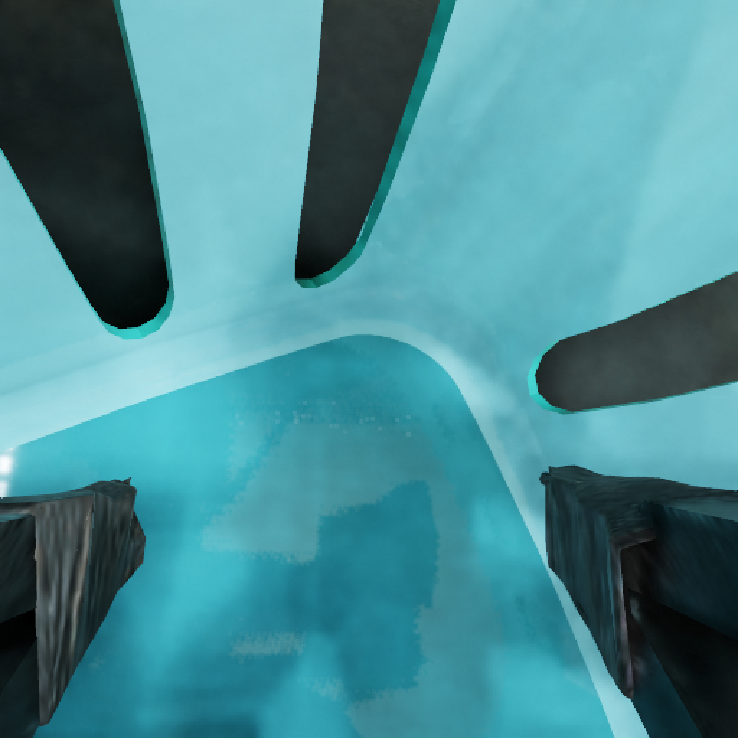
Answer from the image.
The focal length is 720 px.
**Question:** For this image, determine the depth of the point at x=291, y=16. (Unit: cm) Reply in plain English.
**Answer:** The camera sees the point at x=291, y=16 at a depth of 6.4 centimeters.

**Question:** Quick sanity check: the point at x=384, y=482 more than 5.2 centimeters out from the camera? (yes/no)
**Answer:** Yes

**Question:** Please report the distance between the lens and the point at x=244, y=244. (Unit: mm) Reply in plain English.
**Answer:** The point at x=244, y=244 appears at a camera distance of 100 millimeters.

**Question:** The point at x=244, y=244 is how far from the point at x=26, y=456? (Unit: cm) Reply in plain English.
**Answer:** The direct distance between the point at x=26, y=456 and the point at x=244, y=244 works out to 5.2 centimeters.

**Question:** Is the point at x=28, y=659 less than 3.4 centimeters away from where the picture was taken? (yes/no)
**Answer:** No

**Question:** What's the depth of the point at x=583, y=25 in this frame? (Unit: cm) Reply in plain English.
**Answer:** The point at x=583, y=25 lies at roughly 7.5 centimeters from the camera.

